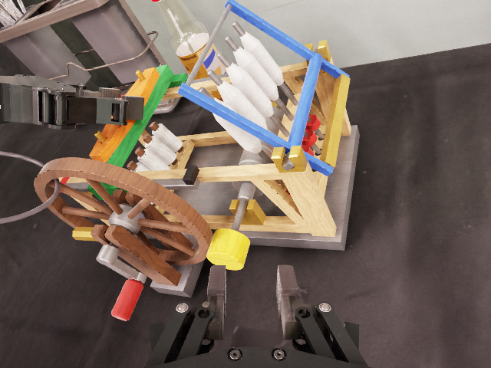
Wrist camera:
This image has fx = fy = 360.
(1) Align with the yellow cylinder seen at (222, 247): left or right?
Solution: left
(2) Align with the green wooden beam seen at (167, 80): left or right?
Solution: left
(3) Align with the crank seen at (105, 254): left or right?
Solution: left
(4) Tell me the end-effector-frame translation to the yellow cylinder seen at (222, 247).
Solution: left 1.8 cm; down 2.8 cm; forward 6.7 cm
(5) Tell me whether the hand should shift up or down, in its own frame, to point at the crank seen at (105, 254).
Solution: down
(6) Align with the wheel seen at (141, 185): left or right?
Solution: left
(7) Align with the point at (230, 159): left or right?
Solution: left
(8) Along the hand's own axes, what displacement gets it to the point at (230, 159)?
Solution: left 1.6 cm; down 2.3 cm; forward 21.4 cm
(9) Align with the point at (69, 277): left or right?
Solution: left
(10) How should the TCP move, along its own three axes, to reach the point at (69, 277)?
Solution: left 19.4 cm; down 14.4 cm; forward 17.2 cm
